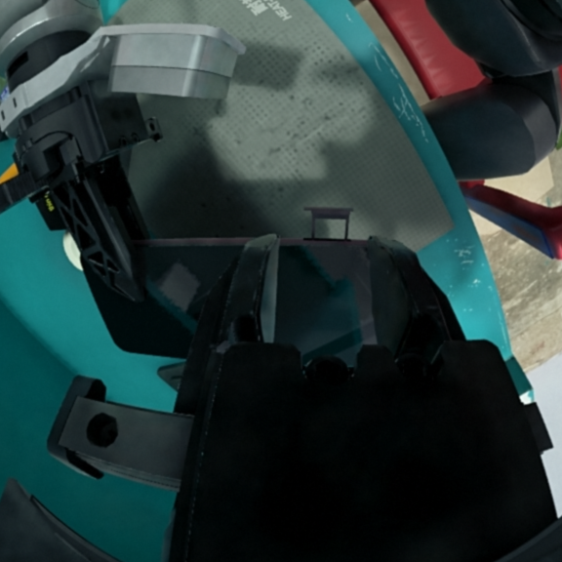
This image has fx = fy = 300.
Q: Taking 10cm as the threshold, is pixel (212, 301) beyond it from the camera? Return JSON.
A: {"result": false}
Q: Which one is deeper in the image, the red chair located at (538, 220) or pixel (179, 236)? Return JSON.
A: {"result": "red chair located at (538, 220)"}
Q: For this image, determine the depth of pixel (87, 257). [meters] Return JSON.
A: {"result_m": 0.125}
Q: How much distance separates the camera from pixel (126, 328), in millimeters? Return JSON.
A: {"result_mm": 168}
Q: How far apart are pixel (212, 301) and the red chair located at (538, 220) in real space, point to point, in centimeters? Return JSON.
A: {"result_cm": 44.1}
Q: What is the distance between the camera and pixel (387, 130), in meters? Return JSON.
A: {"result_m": 0.186}
